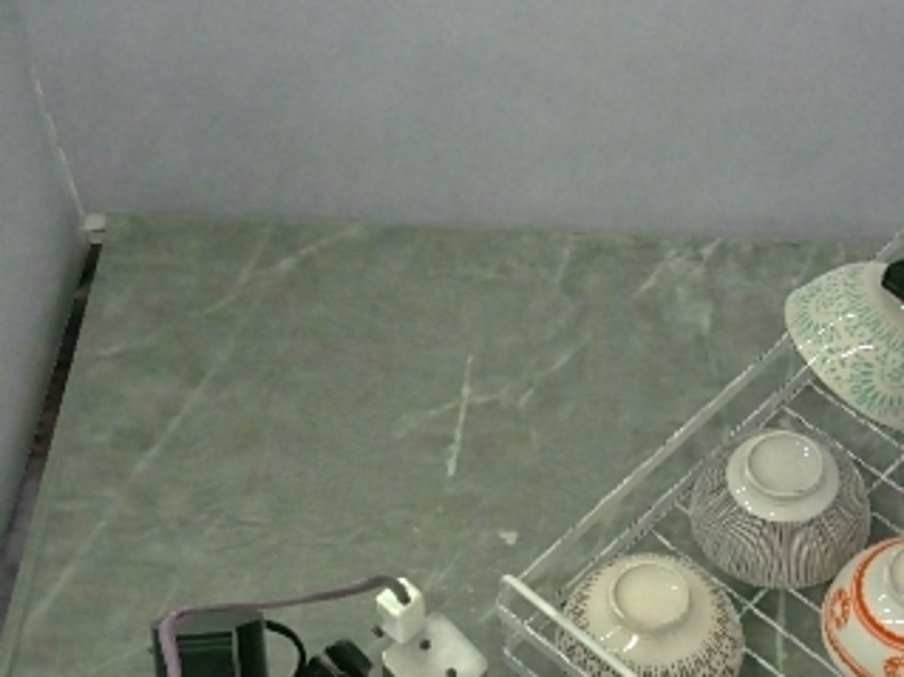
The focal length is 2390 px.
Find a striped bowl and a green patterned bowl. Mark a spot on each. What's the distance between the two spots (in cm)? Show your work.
Striped bowl: pixel (755, 525), depth ≈ 149.8 cm
Green patterned bowl: pixel (857, 358), depth ≈ 139.4 cm
Gap across the image ≈ 10.8 cm
Depth gap = 149.8 − 139.4 = 10.4 cm
Distance = √(gap across the image² + depth gap²) = √(10.8² + 10.4²) = 15.0 cm
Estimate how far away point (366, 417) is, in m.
1.700
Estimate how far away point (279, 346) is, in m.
1.750
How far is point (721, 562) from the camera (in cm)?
152.4
